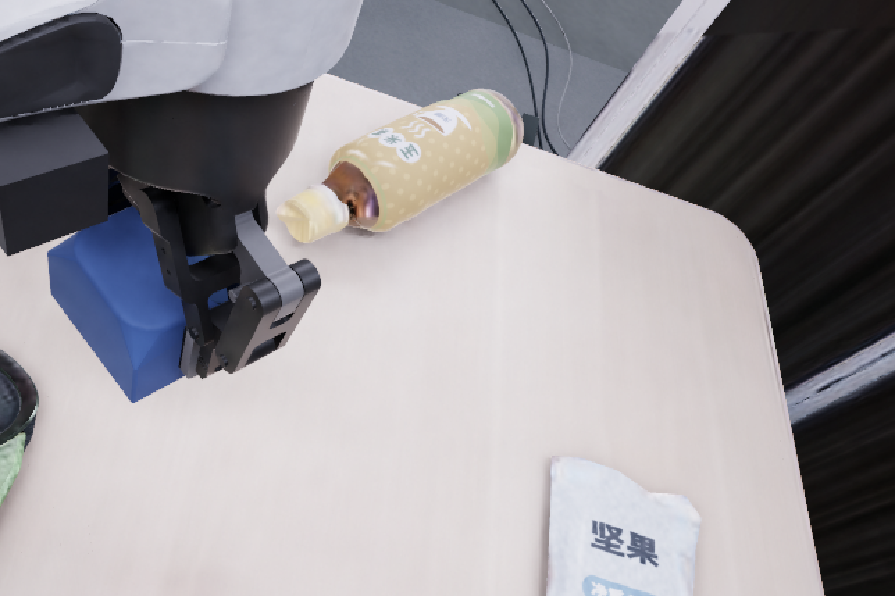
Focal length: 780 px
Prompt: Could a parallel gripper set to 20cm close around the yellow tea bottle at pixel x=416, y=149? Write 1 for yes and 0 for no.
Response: 1

